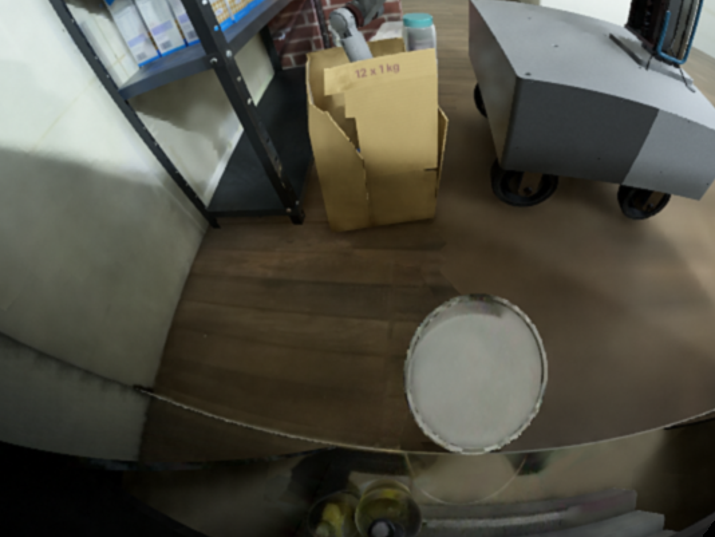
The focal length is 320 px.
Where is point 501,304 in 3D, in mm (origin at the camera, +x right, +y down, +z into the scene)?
(200, 51, 408)

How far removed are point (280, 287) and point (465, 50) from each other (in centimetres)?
138.4

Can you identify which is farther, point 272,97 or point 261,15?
point 272,97

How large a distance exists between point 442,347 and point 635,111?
506 millimetres

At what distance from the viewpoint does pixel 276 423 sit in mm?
562

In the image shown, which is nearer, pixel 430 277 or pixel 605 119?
pixel 605 119

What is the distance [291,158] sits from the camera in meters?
0.83

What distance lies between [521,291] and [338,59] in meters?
0.63

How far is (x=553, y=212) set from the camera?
0.71m

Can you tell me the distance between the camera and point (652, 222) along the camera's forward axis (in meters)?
0.64

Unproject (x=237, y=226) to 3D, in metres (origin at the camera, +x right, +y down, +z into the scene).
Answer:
(-0.332, -0.114, 0.831)

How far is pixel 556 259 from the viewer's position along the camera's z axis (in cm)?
64.5

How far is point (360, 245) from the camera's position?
741 millimetres

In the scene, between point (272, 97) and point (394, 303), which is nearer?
point (394, 303)

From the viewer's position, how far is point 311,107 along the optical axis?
0.47 metres

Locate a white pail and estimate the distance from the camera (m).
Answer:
[498,351], 0.378 m

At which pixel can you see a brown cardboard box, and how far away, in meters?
(367, 101), 0.476 meters

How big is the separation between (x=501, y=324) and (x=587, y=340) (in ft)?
1.11

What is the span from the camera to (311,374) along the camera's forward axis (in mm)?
606
